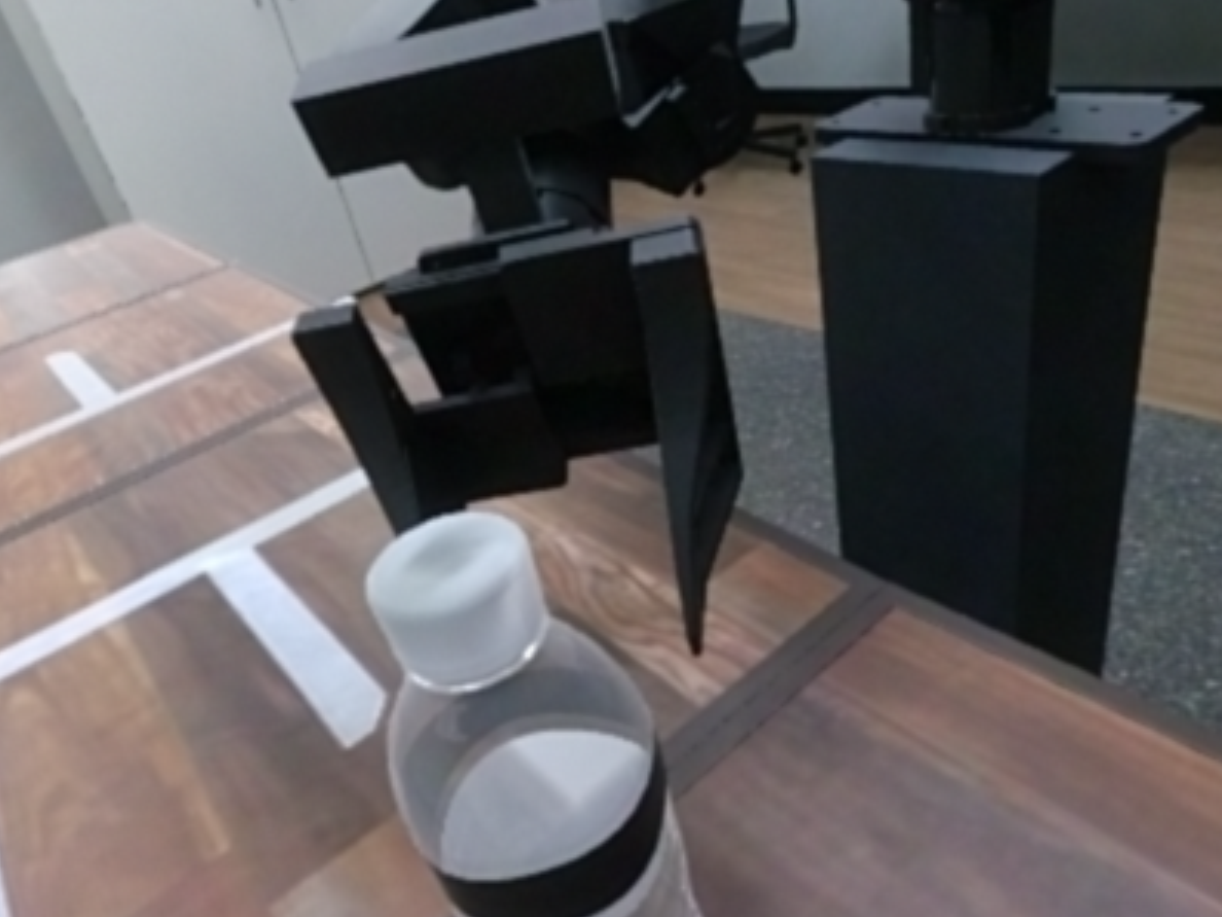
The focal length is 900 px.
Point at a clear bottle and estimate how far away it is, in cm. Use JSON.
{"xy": [547, 798], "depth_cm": 17.9}
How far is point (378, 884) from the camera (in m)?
0.309
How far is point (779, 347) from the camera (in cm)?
216.5
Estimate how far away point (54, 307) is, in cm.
101.6
